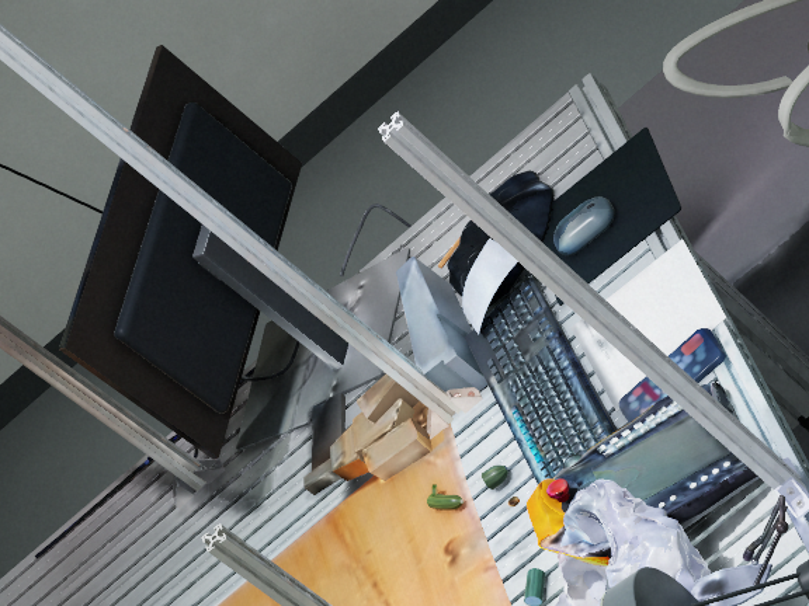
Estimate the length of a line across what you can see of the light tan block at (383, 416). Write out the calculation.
True size: about 9.5 cm
Endpoints: (354, 440), (403, 401)
Size in pixels = sqrt((403 - 354)^2 + (440 - 401)^2) = 63 px
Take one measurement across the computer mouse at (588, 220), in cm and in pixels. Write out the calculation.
True size: about 10.1 cm
Endpoints: (556, 246), (610, 203)
Size in pixels = sqrt((610 - 556)^2 + (246 - 203)^2) = 69 px
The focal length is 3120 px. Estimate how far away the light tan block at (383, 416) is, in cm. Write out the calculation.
Depth = focal length * true size / size in pixels = 3120 * 9.5 / 63 = 470.5 cm
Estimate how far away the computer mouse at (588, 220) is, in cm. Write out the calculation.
Depth = focal length * true size / size in pixels = 3120 * 10.1 / 69 = 456.7 cm
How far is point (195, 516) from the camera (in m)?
4.784
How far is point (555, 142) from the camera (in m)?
4.724
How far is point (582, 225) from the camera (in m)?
4.513
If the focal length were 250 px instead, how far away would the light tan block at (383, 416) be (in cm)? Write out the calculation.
Depth = focal length * true size / size in pixels = 250 * 9.5 / 63 = 37.7 cm
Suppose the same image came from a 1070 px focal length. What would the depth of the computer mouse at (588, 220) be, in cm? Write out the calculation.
Depth = focal length * true size / size in pixels = 1070 * 10.1 / 69 = 156.6 cm
